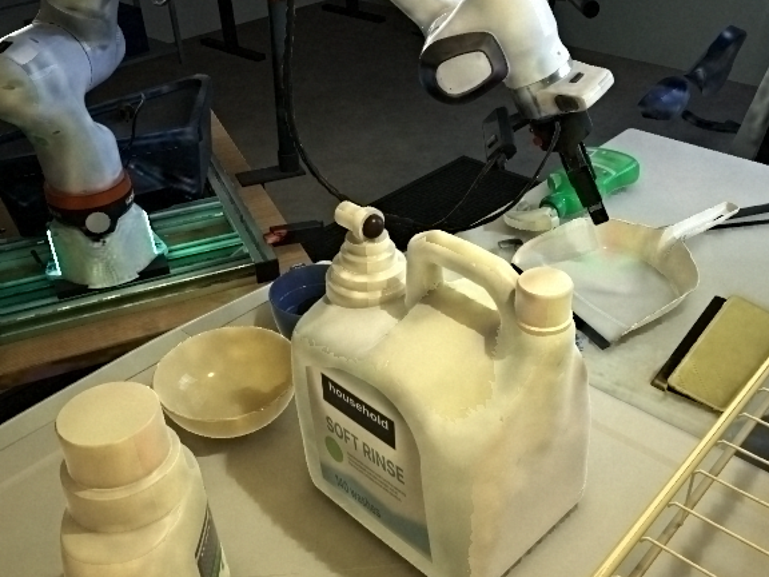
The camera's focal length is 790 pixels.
I need to know which is nearer the camera, the white dustpan or the small white detergent bottle at column 148, row 540. Tell me briefly.
The small white detergent bottle is nearer the lens.
Let's figure out how wide the large white detergent jug at column 479, row 414 is. Tell me briefly.
Approximately 267 mm.
Guess how far the beige bowl is from the lens. Tell me briefly.
About 836 mm from the camera.
